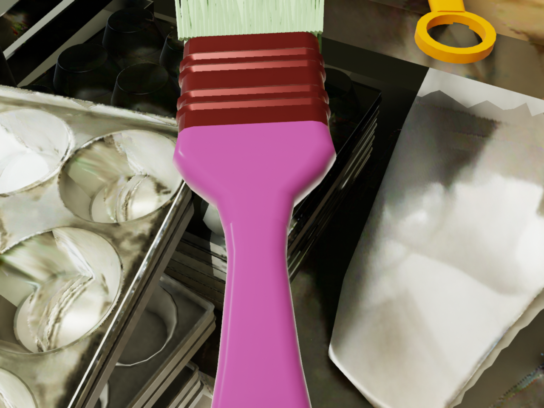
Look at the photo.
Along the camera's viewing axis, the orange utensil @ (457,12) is 8in out.
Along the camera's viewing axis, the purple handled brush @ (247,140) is 5in out.
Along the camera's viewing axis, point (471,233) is 14in out.
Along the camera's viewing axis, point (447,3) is 8in out.
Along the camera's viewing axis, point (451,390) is 16in out.
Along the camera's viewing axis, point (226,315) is 5in out.
